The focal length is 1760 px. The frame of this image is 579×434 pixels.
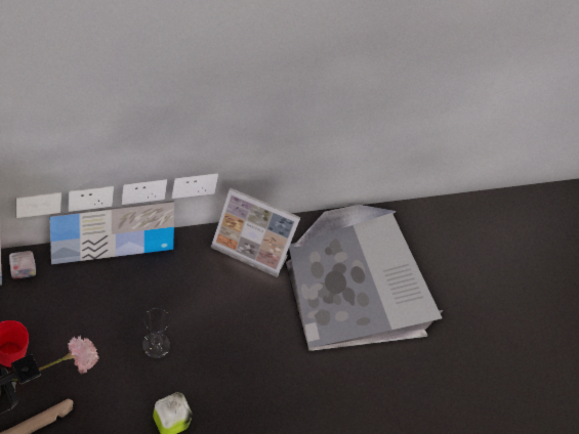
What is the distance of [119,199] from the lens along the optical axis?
3.438 m

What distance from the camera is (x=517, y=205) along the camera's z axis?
374.3cm

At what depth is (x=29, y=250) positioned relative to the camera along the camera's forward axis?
11.624 feet

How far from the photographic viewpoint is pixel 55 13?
2.789 meters

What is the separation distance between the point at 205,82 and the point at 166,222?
1.682ft

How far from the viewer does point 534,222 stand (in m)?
3.731

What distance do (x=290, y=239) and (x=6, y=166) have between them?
595mm

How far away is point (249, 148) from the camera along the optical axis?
3.354 m

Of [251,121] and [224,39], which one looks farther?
[251,121]

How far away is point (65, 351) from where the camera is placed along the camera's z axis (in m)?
3.459

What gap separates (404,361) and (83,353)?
671mm

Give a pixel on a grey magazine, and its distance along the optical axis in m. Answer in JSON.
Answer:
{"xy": [382, 292], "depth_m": 3.588}

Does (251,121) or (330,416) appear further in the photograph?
(330,416)

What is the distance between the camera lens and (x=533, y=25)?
10.284 feet

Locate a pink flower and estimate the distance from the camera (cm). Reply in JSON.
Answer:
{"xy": [85, 362], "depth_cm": 329.8}

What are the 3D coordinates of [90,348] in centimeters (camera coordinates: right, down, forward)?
(-37.3, 24.7, 330.3)

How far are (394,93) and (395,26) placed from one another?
24.8cm

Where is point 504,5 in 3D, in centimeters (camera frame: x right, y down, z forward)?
(37.0, -36.4, 305.1)

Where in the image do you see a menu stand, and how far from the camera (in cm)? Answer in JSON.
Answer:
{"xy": [266, 232], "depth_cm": 349.2}

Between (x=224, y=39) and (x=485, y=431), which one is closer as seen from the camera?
(x=224, y=39)

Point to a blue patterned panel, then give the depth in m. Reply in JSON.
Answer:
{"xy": [100, 234], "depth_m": 3.506}
